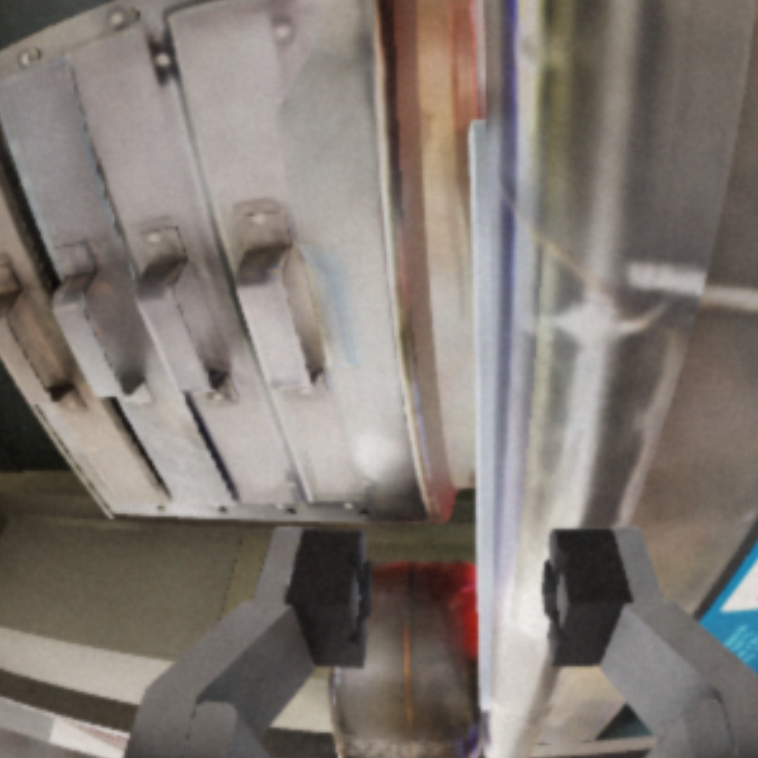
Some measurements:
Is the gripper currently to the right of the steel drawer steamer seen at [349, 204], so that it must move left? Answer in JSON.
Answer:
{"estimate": true}
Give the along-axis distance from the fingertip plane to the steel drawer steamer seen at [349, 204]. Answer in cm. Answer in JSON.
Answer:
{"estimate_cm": 18.0}
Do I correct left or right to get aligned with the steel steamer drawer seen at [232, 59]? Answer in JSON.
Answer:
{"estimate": "left"}
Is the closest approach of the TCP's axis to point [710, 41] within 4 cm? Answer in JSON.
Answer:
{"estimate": false}
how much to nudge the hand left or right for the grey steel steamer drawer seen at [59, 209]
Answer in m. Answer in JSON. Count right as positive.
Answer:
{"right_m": -0.199}
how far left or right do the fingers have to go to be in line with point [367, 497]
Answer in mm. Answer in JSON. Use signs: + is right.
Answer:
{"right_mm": -59}
